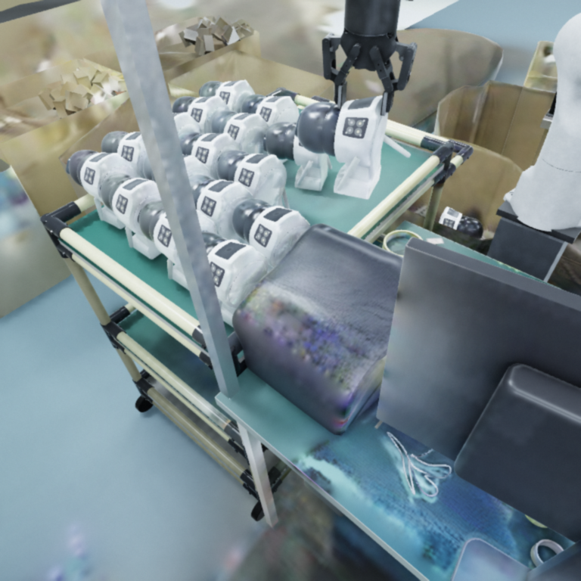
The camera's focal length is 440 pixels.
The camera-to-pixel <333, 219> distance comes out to 101 centimetres.
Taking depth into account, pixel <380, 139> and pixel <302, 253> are 24 centimetres apart.
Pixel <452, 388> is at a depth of 48 centimetres.
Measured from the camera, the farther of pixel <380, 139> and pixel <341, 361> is pixel <380, 139>.
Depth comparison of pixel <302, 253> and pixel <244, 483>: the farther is pixel <244, 483>.
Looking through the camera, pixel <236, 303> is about 74 centimetres away.
